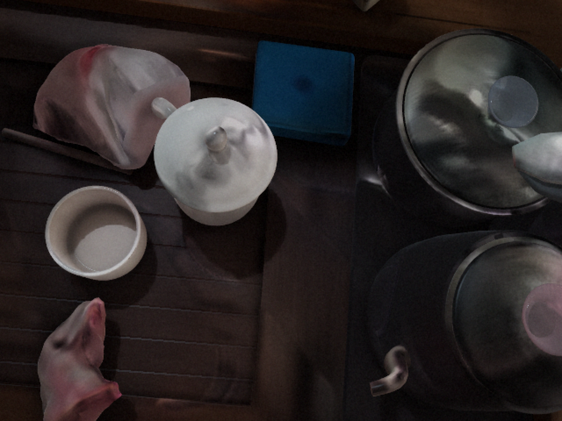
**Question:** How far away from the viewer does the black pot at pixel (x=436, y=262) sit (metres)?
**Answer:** 0.358

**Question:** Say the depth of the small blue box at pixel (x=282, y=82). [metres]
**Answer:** 0.473

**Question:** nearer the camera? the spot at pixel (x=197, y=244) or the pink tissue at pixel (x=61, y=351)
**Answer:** pink tissue at pixel (x=61, y=351)

